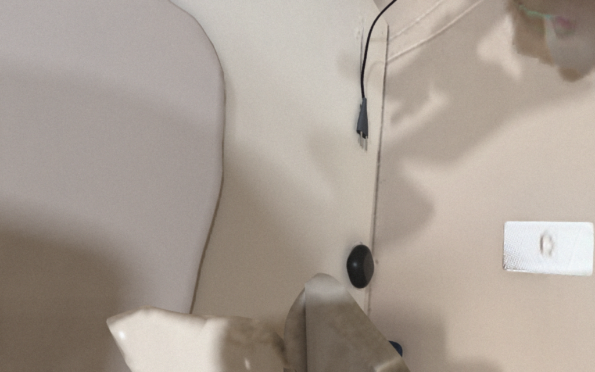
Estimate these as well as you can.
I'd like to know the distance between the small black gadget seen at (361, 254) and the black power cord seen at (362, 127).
about 19.3 centimeters

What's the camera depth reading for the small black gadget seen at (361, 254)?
about 79.0 centimeters

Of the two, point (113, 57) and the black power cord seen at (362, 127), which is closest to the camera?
point (113, 57)

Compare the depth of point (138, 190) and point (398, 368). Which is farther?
point (138, 190)

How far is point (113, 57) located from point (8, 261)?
about 16.4 centimeters

